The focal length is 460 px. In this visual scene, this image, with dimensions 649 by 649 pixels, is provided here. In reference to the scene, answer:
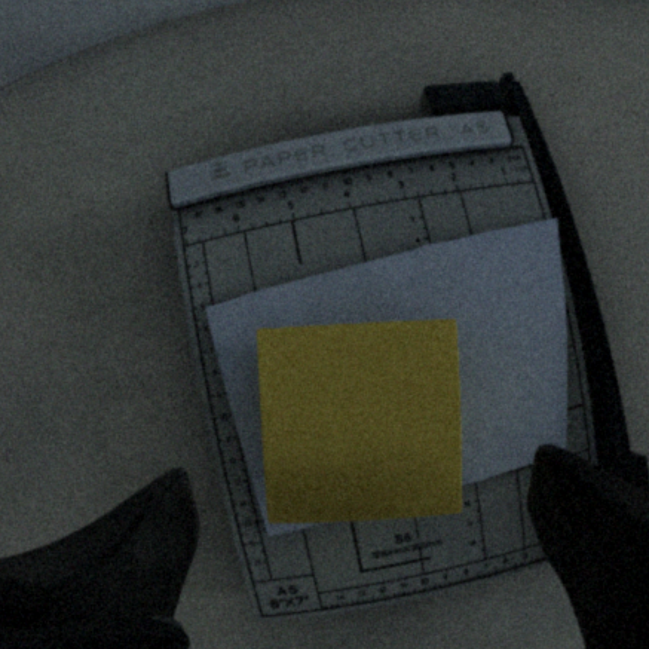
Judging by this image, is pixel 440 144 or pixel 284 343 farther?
pixel 440 144

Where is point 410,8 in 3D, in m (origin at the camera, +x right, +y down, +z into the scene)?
(0.055, -0.204, 0.246)

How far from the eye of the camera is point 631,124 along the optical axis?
23.5 centimetres

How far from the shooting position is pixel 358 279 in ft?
0.645

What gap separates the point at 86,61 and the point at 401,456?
0.314m

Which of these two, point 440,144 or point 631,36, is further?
point 631,36

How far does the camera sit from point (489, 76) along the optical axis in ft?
0.789

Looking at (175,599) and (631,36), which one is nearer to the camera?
(175,599)

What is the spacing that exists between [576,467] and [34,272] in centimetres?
28.8

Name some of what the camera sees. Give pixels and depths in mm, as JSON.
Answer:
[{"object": "black cutter handle", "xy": [617, 437], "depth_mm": 181}, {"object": "yellow cube", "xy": [401, 456], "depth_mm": 133}, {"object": "grey paper cutter", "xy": [447, 177], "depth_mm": 202}]

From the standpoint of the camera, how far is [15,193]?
249mm

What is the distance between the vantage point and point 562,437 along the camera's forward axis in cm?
18.8

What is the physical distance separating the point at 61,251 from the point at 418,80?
23.2cm

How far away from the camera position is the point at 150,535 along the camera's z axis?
3.59 inches

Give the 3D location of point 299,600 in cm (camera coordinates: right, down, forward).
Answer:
(-1.2, 12.8, 18.9)

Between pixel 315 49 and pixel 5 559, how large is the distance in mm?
283

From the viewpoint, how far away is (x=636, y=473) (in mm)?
168

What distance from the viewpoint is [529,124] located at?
0.203 m
